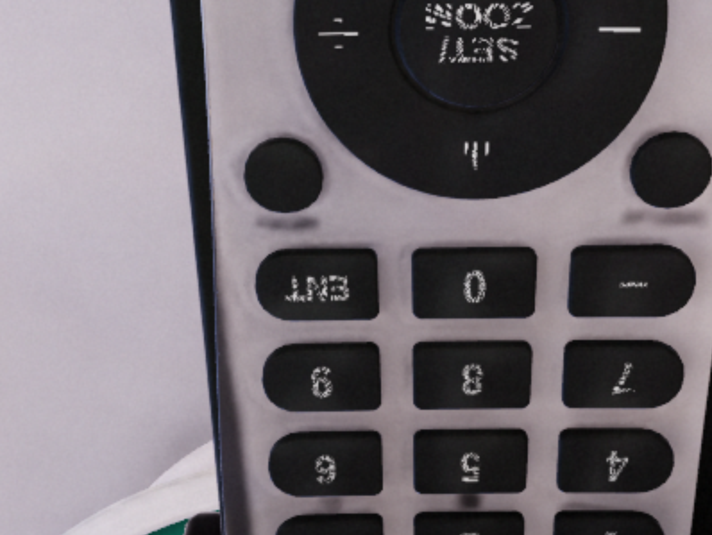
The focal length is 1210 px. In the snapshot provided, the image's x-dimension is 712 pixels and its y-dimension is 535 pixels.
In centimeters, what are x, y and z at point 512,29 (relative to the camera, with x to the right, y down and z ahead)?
(1.3, -1.9, 9.7)

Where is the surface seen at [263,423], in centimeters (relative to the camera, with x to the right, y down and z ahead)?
(-0.9, 1.5, 11.6)

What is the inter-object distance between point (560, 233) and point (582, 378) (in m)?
0.015

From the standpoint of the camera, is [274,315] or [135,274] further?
[135,274]

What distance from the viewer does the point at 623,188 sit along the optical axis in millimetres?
104

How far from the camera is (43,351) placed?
275 mm

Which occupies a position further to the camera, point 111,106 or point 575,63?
point 111,106

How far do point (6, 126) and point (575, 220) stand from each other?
0.571 feet

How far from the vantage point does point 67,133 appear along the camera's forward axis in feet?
0.827

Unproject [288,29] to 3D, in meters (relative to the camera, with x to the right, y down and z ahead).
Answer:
(-0.005, -0.019, 0.098)

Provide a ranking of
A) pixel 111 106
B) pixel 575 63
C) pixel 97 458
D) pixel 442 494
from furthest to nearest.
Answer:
pixel 97 458
pixel 111 106
pixel 442 494
pixel 575 63

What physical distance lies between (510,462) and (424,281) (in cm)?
2.1

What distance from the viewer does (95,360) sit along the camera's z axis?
276mm

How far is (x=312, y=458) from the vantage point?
0.116m

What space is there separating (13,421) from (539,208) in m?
0.206

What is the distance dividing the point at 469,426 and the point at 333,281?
2.1cm

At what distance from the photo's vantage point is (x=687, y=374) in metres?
0.112

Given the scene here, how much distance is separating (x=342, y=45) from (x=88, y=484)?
0.702 ft

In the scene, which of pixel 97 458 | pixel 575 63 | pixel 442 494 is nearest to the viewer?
pixel 575 63

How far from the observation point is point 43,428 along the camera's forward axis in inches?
11.17

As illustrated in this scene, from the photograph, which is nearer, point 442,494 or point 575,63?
point 575,63

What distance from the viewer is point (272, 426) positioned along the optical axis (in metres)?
0.116

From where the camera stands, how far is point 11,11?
0.241 meters
